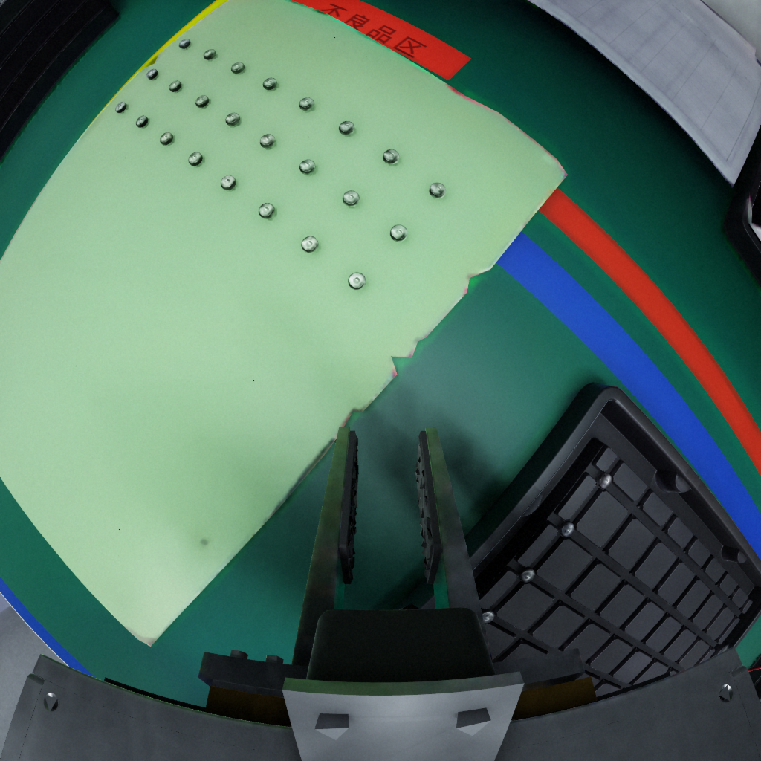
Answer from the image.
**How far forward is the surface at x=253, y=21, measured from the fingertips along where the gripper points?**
about 17.4 centimeters

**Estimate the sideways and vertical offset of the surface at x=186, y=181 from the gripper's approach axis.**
11.4 centimeters left / 10.0 centimeters up

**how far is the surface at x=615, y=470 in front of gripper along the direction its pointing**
about 1.6 centimeters

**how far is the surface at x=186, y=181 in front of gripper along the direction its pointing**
about 10.9 centimeters

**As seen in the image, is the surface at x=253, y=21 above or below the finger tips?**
above

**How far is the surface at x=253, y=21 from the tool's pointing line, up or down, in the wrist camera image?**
21.6 centimeters up

